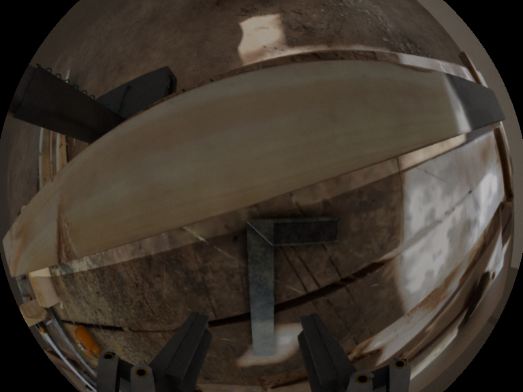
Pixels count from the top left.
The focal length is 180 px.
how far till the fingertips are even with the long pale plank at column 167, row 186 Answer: 9 millimeters
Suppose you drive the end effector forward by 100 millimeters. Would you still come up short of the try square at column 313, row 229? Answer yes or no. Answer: no
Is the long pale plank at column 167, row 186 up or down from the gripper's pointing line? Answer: up
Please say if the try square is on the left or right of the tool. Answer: right
